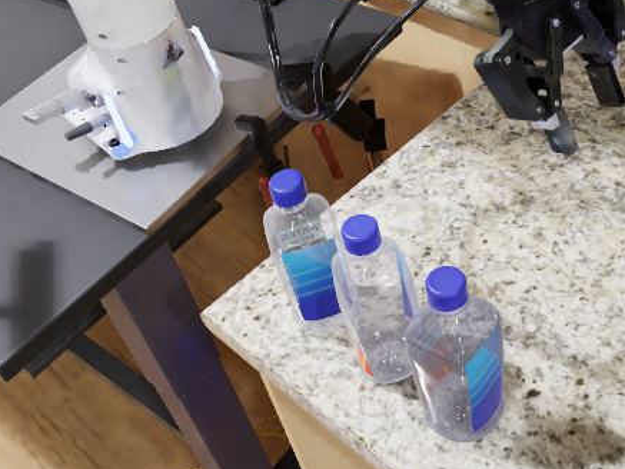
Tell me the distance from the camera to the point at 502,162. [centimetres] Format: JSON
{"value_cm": 98.0}
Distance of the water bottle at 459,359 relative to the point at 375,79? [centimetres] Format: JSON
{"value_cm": 96.8}
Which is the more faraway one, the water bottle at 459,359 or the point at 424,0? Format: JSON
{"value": "water bottle at 459,359"}
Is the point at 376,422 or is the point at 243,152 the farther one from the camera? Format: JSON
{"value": "point at 243,152"}
